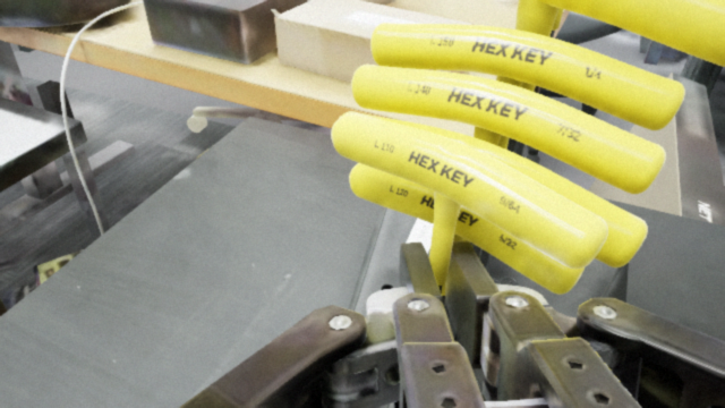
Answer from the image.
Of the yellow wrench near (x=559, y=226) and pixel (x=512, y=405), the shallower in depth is pixel (x=512, y=405).
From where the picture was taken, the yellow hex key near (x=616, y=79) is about 6 in away.
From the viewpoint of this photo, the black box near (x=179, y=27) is 20 in away.
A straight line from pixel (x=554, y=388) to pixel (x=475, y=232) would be 3 in long.
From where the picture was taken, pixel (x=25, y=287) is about 51 in away.
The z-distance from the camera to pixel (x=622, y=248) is 6 in.
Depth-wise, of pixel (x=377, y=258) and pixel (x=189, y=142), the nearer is pixel (x=377, y=258).
